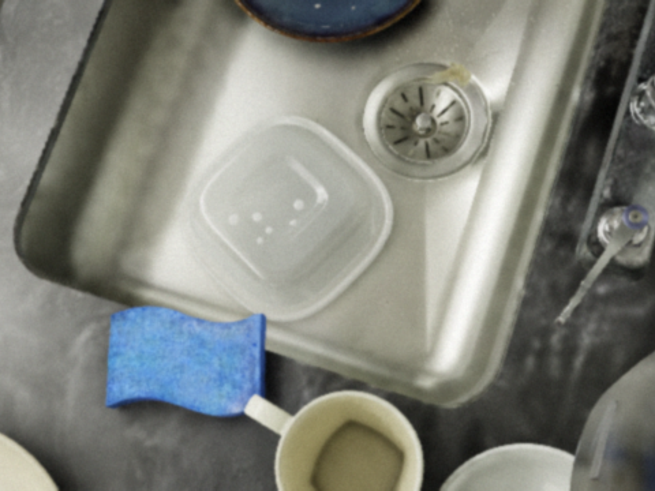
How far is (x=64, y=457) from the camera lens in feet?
2.46

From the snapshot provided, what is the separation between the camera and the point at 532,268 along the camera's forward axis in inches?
29.65

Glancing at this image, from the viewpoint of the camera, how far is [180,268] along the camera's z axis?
3.042 feet

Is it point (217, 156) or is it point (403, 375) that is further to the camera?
point (217, 156)

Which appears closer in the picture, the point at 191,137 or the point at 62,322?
the point at 62,322

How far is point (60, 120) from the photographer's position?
0.82 m

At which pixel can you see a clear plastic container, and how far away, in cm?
(264, 231), 87.1 cm

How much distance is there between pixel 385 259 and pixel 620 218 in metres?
0.27

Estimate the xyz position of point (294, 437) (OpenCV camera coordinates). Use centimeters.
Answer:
(-2.2, 12.5, 65.5)

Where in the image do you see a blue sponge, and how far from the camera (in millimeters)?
(160, 345), 740 millimeters

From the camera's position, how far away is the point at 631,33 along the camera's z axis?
2.593 feet

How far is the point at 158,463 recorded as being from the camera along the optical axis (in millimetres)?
742

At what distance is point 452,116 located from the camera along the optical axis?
0.96 meters

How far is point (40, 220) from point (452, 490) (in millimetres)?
415

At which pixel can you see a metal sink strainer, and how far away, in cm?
[430,134], 96.5 cm

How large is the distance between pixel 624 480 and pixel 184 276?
0.68m

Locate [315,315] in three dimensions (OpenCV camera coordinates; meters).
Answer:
(-0.010, 0.064, 0.906)

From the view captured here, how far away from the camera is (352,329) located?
2.951ft

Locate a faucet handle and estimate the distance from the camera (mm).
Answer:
(625, 229), 688 mm

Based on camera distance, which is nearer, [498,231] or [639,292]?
[639,292]

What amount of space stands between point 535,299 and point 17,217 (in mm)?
411
